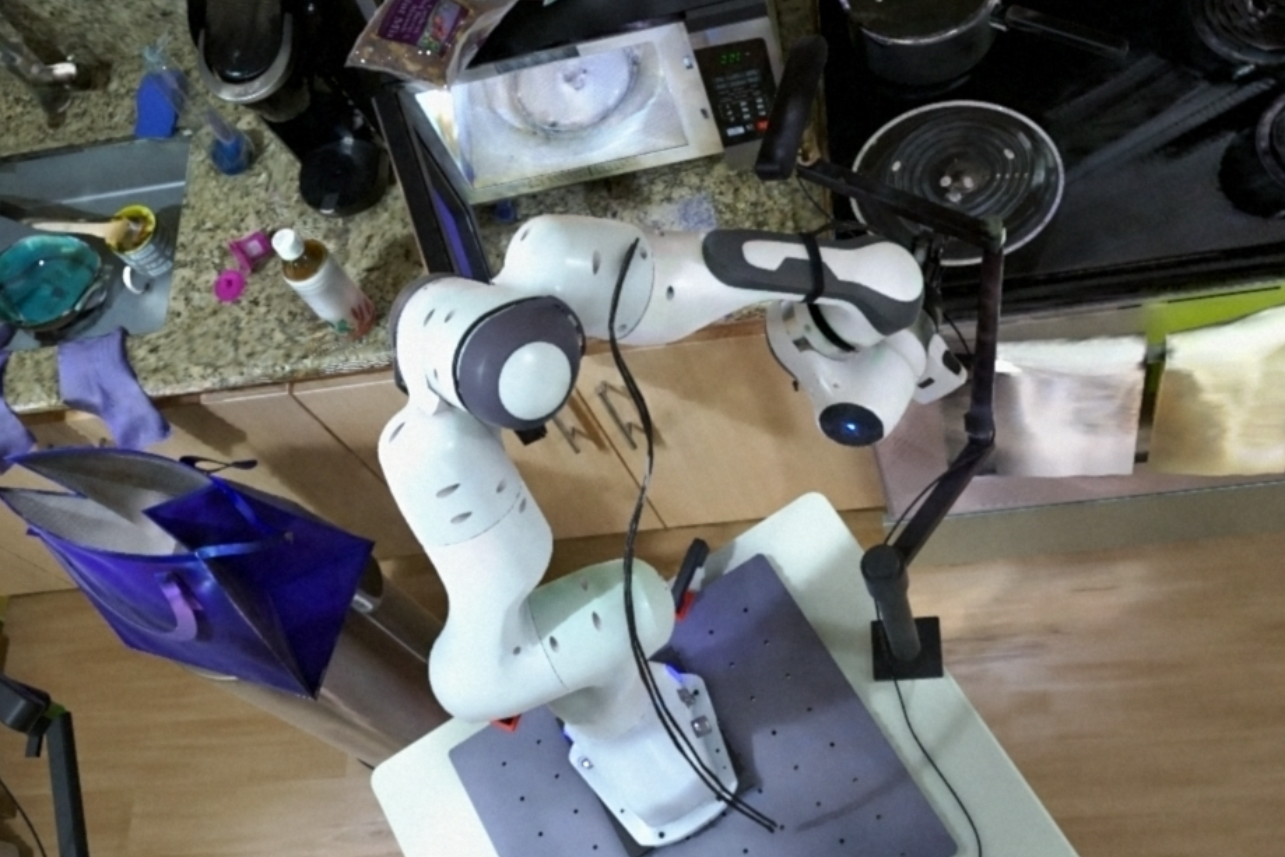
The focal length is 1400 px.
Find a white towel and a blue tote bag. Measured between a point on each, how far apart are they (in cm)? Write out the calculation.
White towel: at (1078, 408), depth ≈ 179.3 cm
Blue tote bag: at (183, 555), depth ≈ 165.4 cm
Gap in the image plane ≈ 110.7 cm
Depth gap = 179.3 - 165.4 = 13.9 cm
Total distance = √(gap in the image plane² + depth gap²) = √(110.7² + 13.9²) = 111.6 cm
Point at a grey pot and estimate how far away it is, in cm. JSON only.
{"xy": [983, 30], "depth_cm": 174.9}
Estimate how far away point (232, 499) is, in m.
1.677
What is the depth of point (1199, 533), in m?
2.386
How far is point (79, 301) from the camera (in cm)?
217.9
